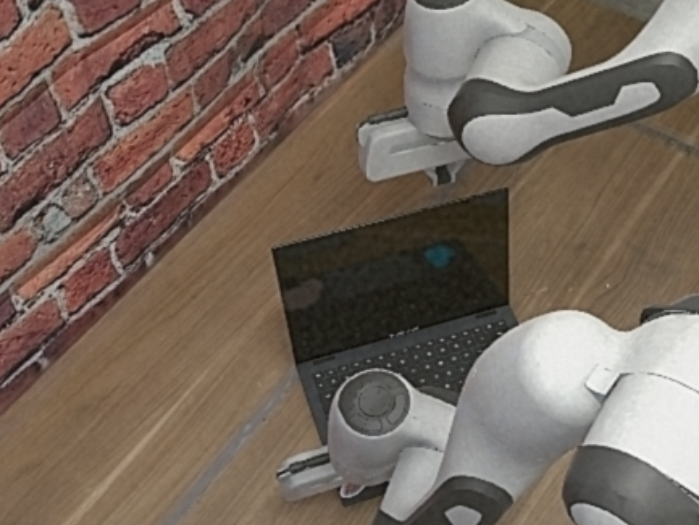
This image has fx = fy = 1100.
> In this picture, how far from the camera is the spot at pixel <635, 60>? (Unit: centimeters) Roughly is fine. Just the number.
101
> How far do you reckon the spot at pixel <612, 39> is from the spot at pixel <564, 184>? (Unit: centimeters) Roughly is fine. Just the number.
34
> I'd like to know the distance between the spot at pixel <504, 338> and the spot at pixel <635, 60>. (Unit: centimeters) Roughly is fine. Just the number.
32
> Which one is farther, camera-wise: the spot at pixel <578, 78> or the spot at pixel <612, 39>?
spot at pixel <612, 39>
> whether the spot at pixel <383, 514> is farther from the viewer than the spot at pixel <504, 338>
Yes.
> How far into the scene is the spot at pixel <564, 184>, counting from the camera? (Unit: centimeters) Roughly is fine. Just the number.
163
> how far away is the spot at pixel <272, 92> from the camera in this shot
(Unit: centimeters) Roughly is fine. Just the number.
167
